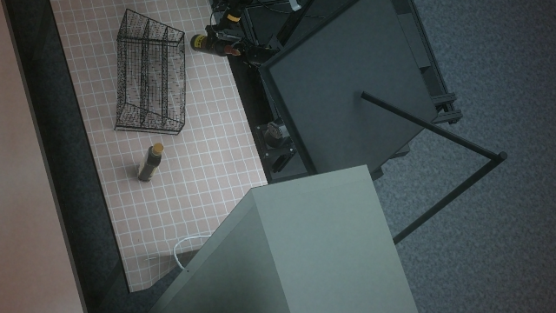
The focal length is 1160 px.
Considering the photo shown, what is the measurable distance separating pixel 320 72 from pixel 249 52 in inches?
31.96

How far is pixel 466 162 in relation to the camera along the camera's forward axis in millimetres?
5227

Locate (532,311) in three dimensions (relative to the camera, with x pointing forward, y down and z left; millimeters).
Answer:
(5044, 674, -1105)

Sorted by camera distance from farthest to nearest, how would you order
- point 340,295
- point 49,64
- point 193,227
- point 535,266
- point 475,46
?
point 475,46 > point 535,266 > point 49,64 > point 193,227 > point 340,295

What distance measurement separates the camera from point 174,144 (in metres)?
4.002

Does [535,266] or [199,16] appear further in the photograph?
[535,266]

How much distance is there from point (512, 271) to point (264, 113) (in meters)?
1.345

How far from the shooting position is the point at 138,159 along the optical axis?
394.3 centimetres

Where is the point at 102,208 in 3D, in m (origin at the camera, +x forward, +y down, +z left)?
(4.635, 0.206, 0.699)

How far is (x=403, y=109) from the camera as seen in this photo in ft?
10.417

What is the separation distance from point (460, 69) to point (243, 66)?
1176 mm

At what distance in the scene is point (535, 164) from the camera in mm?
5335

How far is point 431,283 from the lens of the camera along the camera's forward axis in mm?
4948

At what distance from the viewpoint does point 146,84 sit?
12.719 ft

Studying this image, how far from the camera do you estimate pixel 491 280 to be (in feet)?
16.539

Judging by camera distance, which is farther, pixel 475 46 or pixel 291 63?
pixel 475 46

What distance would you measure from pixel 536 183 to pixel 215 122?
1869 mm
